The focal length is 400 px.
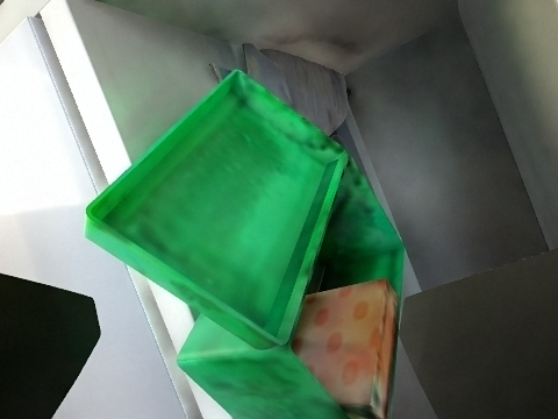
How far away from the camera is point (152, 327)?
0.20 metres

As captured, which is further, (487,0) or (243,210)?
(487,0)

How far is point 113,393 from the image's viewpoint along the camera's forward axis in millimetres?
220

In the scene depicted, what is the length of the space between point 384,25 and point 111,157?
34.7 cm

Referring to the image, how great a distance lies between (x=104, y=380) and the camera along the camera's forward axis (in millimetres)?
221

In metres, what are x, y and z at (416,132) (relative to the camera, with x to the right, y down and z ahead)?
(0.189, -0.106, 0.551)

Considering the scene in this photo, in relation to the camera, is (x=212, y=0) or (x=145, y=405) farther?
(x=212, y=0)

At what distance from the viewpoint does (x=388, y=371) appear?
0.18 meters

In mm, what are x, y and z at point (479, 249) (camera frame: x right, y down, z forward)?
(272, 54, 546)

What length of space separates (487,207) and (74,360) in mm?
551

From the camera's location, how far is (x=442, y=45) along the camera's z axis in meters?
0.52

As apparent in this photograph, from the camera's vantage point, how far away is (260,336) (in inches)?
5.48

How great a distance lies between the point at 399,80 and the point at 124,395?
49.9cm

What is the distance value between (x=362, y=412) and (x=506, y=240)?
0.45 m

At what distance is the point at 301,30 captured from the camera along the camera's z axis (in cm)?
35.0

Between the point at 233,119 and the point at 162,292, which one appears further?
the point at 233,119

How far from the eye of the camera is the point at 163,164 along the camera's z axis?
0.17 meters
